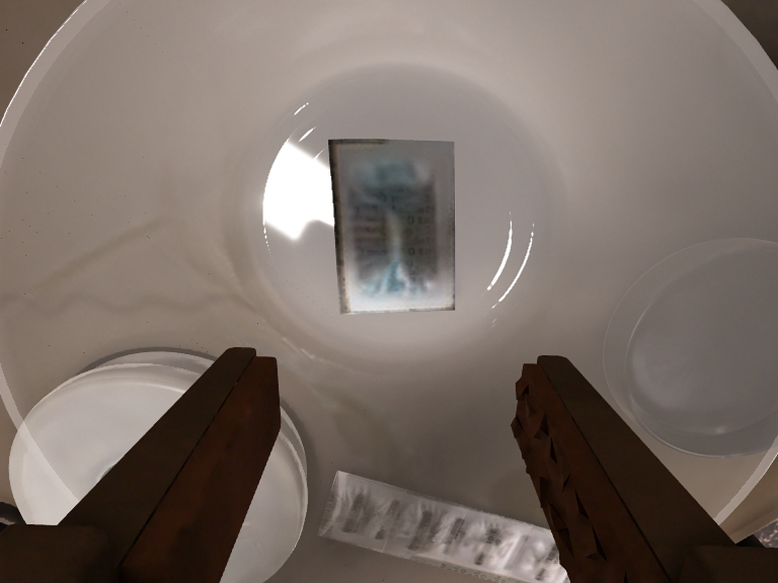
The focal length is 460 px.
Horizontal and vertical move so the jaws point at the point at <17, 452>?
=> 12.4 cm left; 6.4 cm down
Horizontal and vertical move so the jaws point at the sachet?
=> 0.1 cm right; 0.2 cm up
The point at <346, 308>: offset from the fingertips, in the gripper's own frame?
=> 1.5 cm left; 1.4 cm down; 7.0 cm forward
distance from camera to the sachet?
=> 13.2 cm
